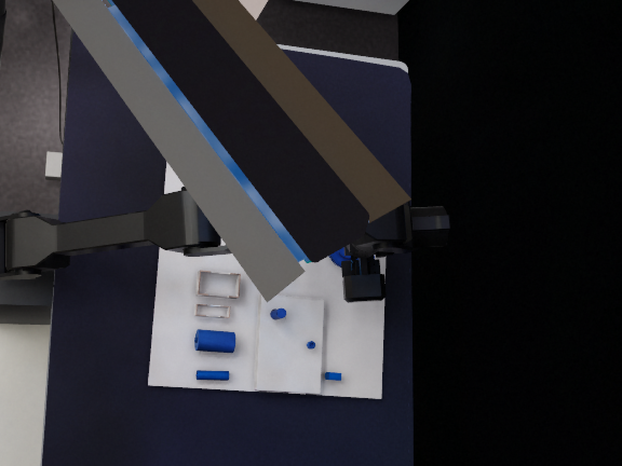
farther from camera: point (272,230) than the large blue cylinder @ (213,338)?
No.
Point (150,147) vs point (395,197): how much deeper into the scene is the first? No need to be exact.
0.6 metres farther.
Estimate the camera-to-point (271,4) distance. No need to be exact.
Maybe 2.3 metres.
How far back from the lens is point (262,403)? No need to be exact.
Around 1.2 metres.
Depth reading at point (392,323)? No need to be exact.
Estimated at 1.3 metres.
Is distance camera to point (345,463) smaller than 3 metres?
Yes.
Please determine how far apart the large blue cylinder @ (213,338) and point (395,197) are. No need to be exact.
Roughly 0.7 metres in a straight line.
